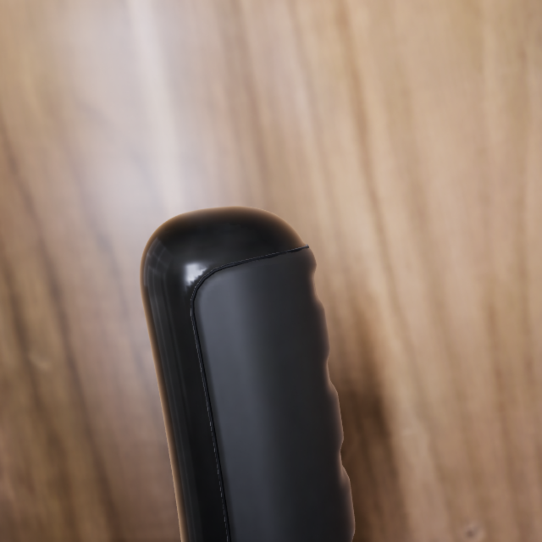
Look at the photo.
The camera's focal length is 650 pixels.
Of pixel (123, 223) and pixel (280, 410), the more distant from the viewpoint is pixel (123, 223).
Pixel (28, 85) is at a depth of 16.0 centimetres.
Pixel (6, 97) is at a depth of 16.0 centimetres.
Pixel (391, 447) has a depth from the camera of 15.7 centimetres.
